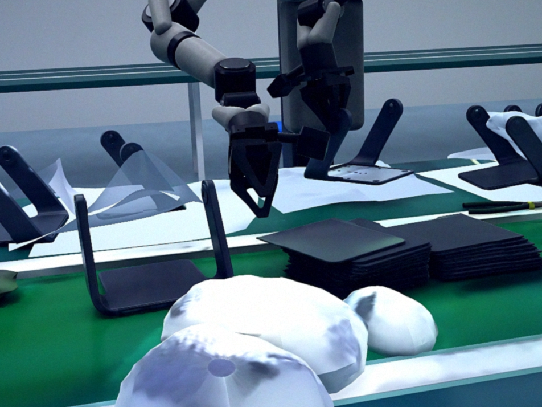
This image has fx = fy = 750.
1. More than 800 mm between the camera and the dark grey plate at <452, 235>?
A. Yes B. No
A
2. is the dark u-shaped bracket at <51, 210> behind the spot at <282, 263> depth-wise
A. Yes B. No
A
3. How far apart, point to point, are the dark grey plate at <452, 235> and the dark u-shaped bracket at <51, 210>?
A. 378 mm B. 664 mm
B
4. Judging from the image, how far is the spot at <439, 161> from the spot at <345, 365>?
A. 1047 mm B. 1630 mm
A
5. what depth is the spot at <152, 336> at
A. 3967 mm B. 820 mm C. 1804 mm
B
